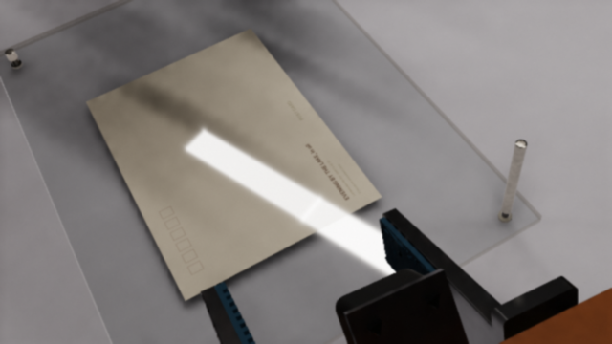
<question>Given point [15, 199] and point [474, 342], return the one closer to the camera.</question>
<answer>Point [474, 342].</answer>
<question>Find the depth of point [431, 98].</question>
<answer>47.9cm.</answer>
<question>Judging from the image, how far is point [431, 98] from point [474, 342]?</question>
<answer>27.0cm.</answer>
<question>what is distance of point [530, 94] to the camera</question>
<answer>47.3cm.</answer>
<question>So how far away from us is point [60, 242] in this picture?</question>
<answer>44.0cm.</answer>
